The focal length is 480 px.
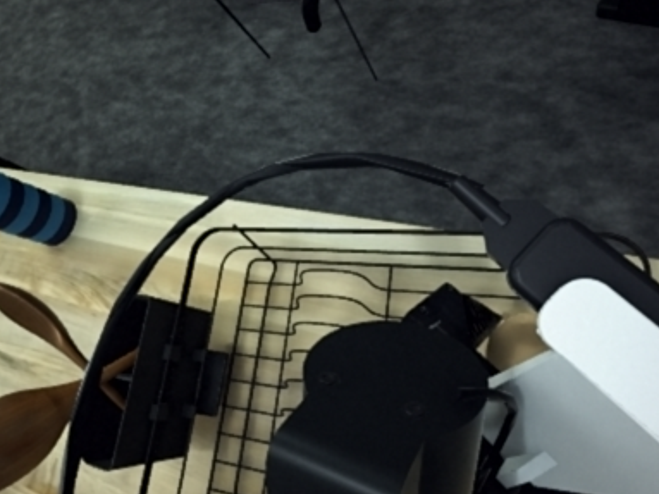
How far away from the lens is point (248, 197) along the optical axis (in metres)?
1.675

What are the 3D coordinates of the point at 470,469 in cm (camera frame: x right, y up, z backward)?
(4.1, -6.4, -14.0)

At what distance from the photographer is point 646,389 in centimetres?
11.7

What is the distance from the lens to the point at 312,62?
5.655 ft

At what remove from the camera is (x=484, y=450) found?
21.3cm

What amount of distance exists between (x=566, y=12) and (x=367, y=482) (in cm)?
164.1

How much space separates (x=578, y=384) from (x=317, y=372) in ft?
0.239

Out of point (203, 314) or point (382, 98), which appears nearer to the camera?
point (203, 314)

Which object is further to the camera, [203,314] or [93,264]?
[93,264]

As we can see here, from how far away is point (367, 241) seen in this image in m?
0.522

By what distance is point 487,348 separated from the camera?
12.63 inches

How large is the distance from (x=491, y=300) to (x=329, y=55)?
145.2 cm

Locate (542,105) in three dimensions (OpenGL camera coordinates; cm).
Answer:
(61.0, 40.3, -135.2)

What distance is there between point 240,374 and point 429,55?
132.7cm

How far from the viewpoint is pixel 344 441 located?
12.2 centimetres

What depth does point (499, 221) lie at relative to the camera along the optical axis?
0.466ft

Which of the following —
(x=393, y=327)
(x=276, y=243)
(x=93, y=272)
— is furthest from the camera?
(x=93, y=272)
